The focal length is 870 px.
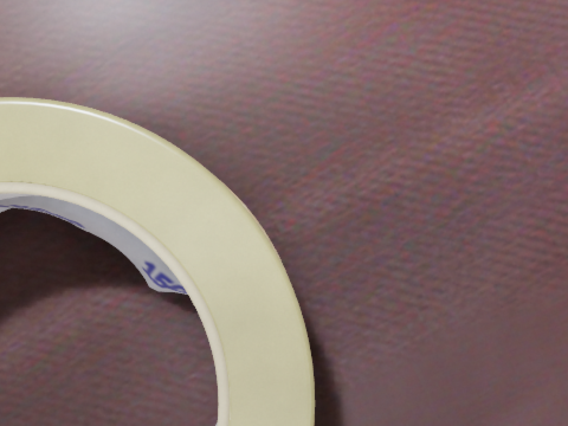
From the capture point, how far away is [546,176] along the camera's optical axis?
0.673ft

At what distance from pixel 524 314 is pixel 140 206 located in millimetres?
99

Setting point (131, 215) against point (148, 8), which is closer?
point (131, 215)

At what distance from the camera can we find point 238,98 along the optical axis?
204mm

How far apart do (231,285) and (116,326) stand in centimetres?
5.7

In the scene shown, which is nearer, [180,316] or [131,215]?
[131,215]

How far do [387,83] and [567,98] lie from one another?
0.042 m

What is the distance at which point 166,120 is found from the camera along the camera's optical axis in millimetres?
203

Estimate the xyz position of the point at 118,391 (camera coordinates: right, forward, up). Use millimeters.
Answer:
(-39, 203, -42)

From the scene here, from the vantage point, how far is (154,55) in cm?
20.3

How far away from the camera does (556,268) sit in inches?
8.08

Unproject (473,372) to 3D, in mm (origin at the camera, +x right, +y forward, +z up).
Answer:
(45, 205, -37)

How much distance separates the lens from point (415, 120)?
0.205 meters

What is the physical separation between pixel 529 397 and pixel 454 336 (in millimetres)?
22

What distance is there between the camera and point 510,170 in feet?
0.673

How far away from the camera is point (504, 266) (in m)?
0.205

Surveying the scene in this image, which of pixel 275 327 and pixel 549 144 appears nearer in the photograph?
pixel 275 327
